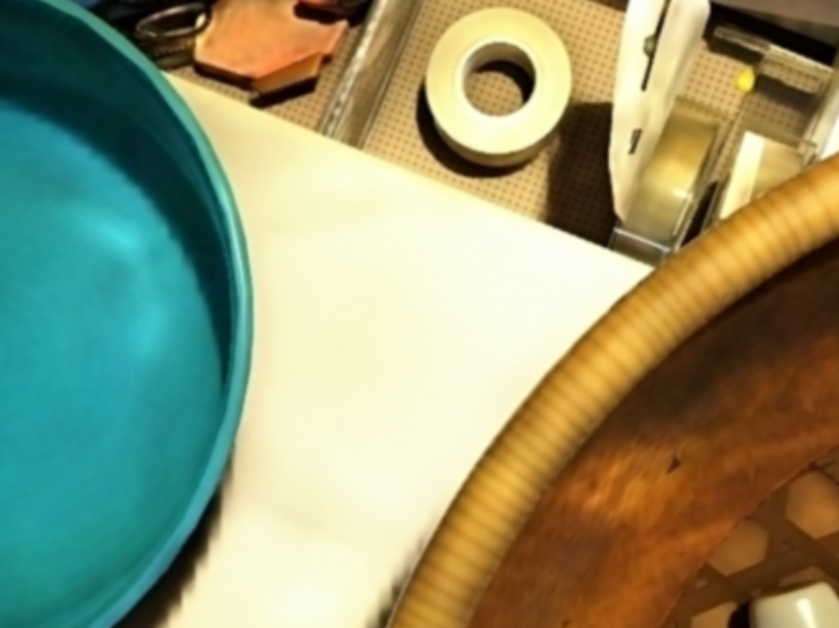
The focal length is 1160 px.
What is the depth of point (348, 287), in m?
0.21
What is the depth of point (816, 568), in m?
0.19
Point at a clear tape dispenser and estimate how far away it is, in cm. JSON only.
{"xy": [648, 128], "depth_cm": 34.5}
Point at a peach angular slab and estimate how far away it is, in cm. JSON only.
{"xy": [276, 33], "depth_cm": 42.2}
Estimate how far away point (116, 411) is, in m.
0.21
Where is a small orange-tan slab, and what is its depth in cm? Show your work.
Location: (304, 74)
Edges: (257, 91), (323, 61)
Size in pixels = sqrt((323 - 257)^2 + (91 - 61)^2) = 72 px
Actual size ≈ 2.6 cm
Depth = focal length * actual size / size in pixels = 1160 * 2.6 / 72 = 41.9 cm
